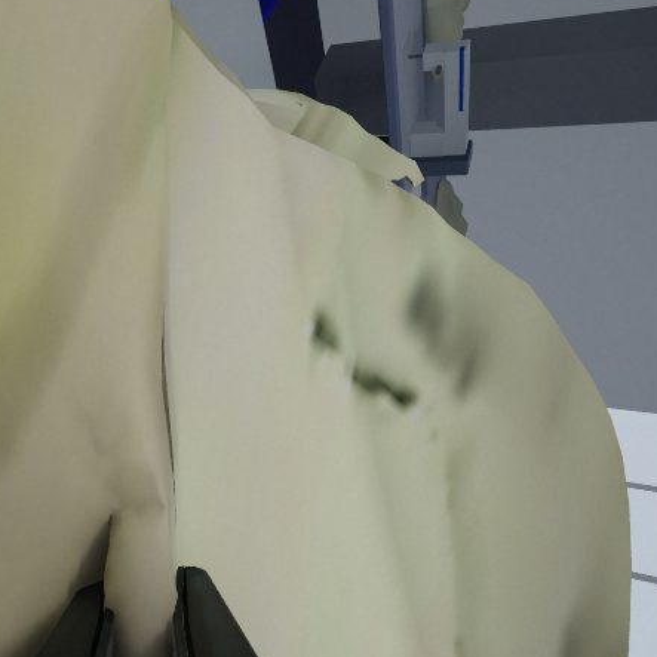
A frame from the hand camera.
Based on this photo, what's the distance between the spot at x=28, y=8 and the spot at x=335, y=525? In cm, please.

About 13.7 centimetres apart.

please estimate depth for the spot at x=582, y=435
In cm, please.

28.8 centimetres.

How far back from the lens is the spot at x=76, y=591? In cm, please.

Close to 8.0 centimetres.

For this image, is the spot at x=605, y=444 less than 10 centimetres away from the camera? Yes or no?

no

